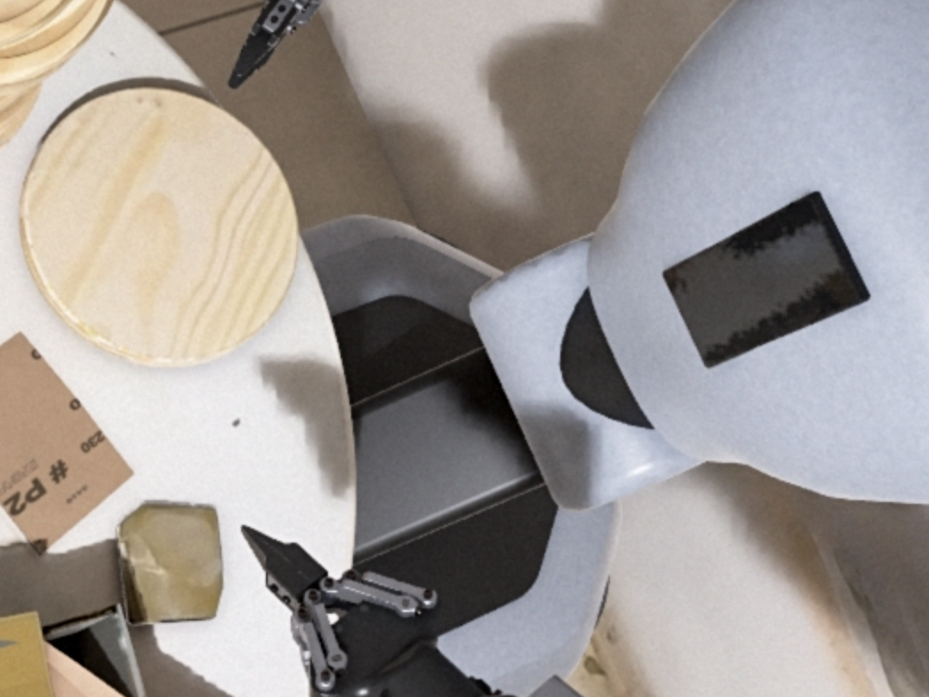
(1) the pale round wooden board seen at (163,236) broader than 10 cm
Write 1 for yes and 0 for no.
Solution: 1
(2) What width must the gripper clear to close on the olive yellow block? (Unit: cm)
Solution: Approximately 7 cm.
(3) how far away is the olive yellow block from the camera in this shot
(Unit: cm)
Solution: Approximately 132 cm.
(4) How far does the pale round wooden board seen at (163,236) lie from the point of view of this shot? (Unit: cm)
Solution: Approximately 138 cm.
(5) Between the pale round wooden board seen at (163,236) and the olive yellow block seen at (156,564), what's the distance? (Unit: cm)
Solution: Approximately 23 cm.
